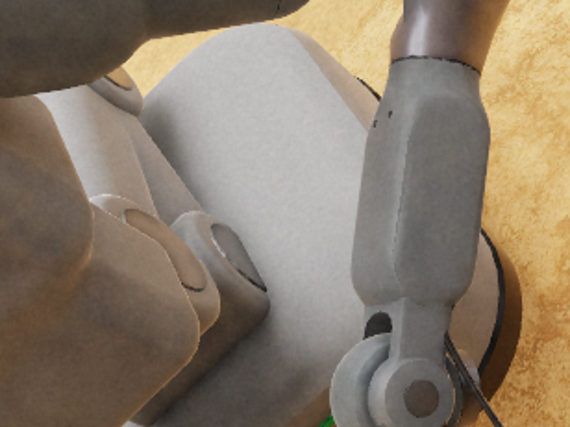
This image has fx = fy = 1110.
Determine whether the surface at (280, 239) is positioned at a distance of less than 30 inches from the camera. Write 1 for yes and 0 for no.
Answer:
0
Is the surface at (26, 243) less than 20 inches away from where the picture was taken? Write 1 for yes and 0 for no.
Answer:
0
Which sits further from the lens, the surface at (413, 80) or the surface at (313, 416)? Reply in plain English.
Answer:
When the surface at (313, 416) and the surface at (413, 80) are compared by camera distance, the farther is the surface at (313, 416).
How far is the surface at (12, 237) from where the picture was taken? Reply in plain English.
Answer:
Measured from the camera, the surface at (12, 237) is 29.9 inches away.
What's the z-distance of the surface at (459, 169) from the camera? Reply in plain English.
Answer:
The surface at (459, 169) is at a depth of 30.9 inches.
